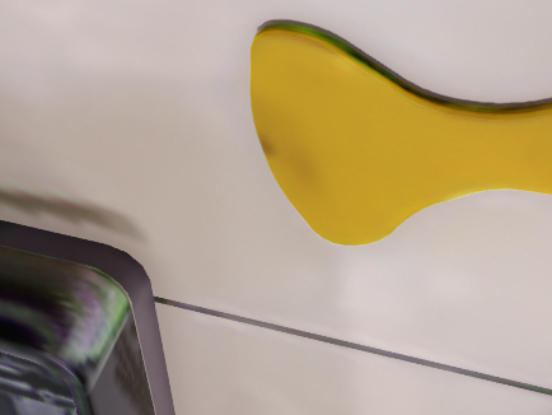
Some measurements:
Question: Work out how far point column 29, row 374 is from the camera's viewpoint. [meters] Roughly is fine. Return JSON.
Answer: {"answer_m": 0.28}

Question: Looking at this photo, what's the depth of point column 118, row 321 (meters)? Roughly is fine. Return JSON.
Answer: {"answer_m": 0.27}

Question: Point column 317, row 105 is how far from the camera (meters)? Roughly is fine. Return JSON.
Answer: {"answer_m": 0.23}

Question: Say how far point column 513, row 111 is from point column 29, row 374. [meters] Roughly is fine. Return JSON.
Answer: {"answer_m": 0.12}

